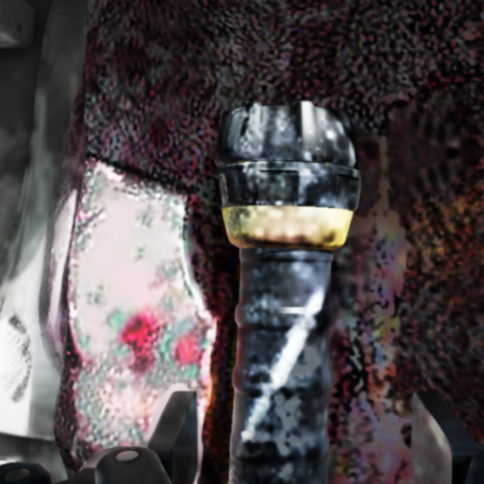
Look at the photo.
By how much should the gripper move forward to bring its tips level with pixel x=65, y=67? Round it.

It's 8 in.

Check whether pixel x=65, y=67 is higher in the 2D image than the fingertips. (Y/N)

Y.

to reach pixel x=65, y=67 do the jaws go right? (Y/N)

N.

